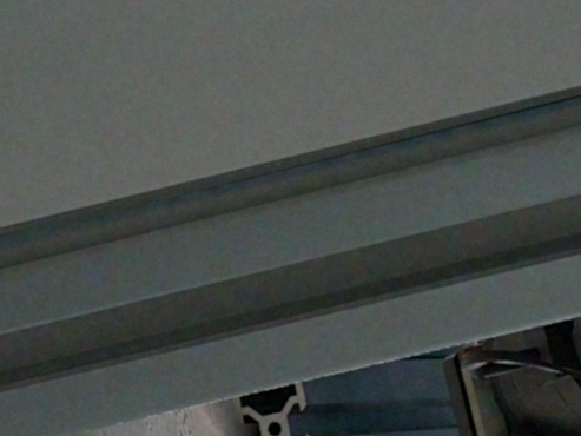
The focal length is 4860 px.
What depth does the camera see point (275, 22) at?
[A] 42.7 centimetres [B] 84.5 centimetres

B

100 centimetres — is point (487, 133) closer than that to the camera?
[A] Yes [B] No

A

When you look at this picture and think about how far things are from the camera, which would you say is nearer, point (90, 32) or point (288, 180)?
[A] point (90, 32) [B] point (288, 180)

B

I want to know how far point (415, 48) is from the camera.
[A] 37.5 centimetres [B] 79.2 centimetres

B

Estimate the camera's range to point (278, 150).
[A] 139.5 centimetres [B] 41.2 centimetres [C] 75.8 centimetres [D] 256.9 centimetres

C

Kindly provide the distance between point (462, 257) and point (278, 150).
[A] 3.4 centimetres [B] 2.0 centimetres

A

